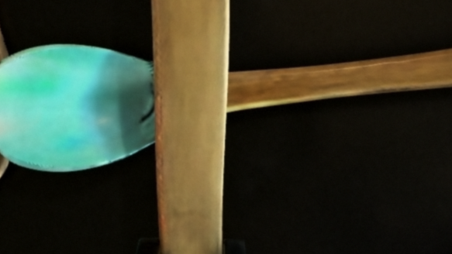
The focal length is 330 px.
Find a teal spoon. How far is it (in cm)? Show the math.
Location: (18, 101)
Edge pixels: (66, 44), (66, 171)
Size in pixels = 171 - 44 = 127 px
Real size ~ 5.7 cm
Distance from the camera = focal length * real size / size in pixels = 330 * 5.7 / 127 = 14.8 cm
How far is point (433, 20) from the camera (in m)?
0.158
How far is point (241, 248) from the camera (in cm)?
11.0
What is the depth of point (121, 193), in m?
0.180
